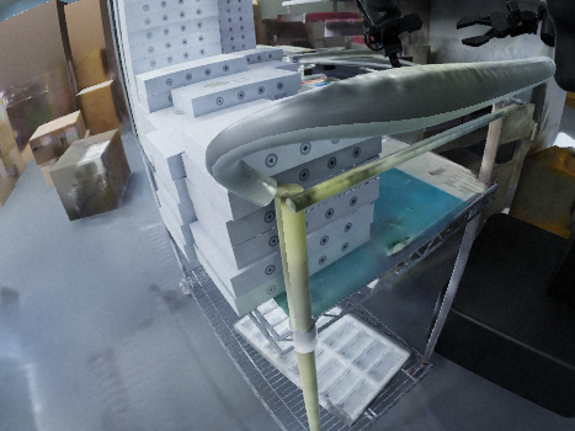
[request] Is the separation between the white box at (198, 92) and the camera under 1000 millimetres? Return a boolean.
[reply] true
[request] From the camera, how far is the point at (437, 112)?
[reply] 138 millimetres
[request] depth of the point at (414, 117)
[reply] 132 millimetres
